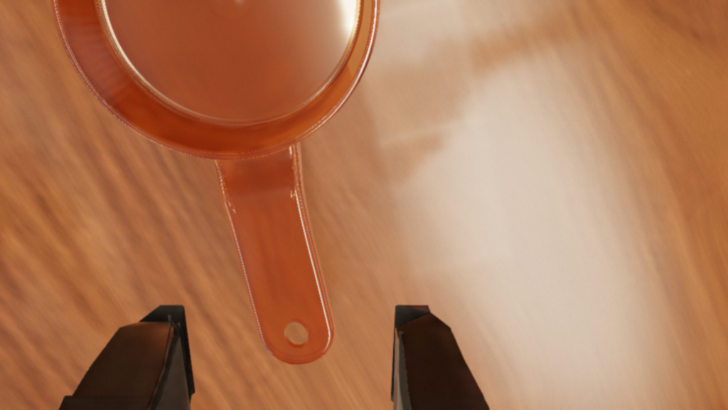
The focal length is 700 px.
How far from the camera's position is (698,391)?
0.788 feet

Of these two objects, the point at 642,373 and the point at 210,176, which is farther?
the point at 642,373

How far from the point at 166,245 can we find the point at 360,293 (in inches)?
2.54

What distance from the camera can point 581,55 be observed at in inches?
7.89

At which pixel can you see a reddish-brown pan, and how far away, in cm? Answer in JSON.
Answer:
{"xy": [226, 101], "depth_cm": 20.4}

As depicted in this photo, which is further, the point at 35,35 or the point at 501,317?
the point at 501,317

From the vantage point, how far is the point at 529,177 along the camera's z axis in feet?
0.701

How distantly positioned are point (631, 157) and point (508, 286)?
56 millimetres

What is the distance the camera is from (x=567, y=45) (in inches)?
7.85

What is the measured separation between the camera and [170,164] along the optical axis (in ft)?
0.704

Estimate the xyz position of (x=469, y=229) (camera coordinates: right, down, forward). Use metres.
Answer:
(0.033, 0.008, 0.220)

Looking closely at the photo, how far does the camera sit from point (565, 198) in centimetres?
21.6

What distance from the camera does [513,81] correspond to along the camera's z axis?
0.203 meters

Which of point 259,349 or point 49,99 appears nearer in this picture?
point 49,99

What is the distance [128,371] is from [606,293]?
0.159 m

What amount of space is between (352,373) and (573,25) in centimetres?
13.3

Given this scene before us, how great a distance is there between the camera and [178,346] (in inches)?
5.33

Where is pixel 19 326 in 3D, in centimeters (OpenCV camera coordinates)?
(-11.7, 4.1, 23.6)
